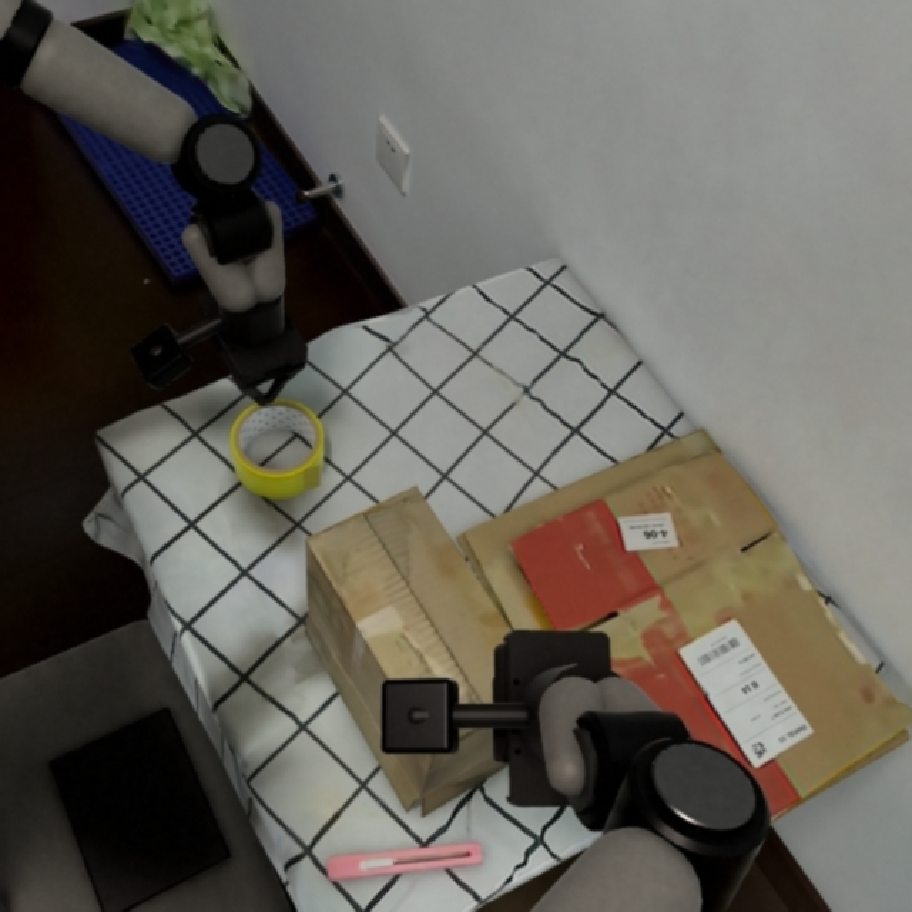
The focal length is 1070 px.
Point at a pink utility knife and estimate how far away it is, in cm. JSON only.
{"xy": [455, 855], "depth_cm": 92.7}
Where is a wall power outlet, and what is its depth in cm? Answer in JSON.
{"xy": [399, 173], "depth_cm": 161.0}
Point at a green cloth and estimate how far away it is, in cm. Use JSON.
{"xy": [174, 29], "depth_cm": 208.8}
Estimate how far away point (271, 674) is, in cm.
100.3
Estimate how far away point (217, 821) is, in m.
1.256
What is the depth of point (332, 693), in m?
1.000
